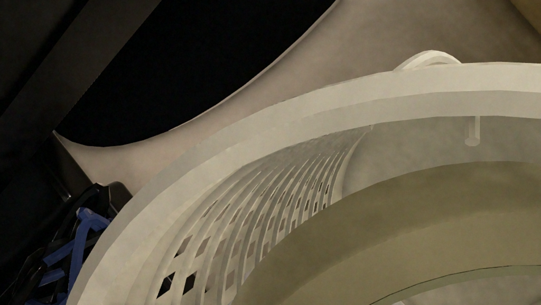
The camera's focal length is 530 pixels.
1. Is point [384, 61] further away from the camera than point [458, 239]?
Yes
2. How far does point [56, 246] lie from the point of view of this shot? A rough figure will do.
Depth: 24 centimetres.
3. Estimate the true distance between point [27, 88] and point [213, 25]. A rough figure will do.
The distance is about 8 centimetres.
